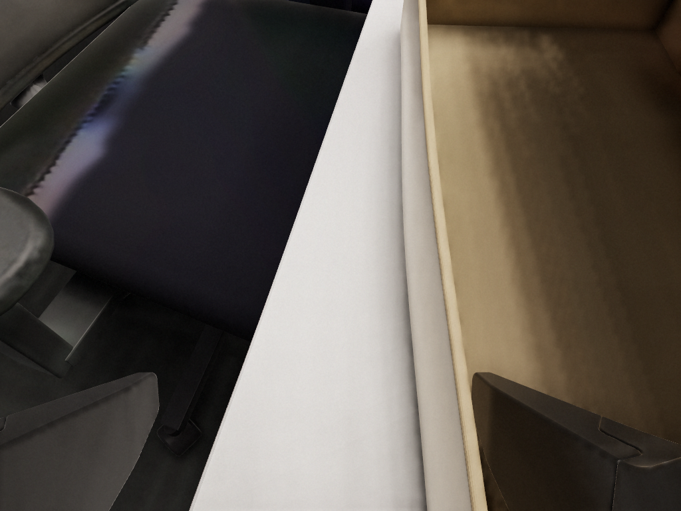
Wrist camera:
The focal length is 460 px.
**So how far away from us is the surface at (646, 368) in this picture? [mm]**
Around 133 mm.

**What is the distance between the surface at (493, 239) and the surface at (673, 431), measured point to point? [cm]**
approx 7.3 cm

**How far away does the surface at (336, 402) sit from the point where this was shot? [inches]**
Estimated at 5.1 in.

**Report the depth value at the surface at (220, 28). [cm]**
Somewhere near 58.6 cm.

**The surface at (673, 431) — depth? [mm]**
About 124 mm from the camera.

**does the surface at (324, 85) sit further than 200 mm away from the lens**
Yes

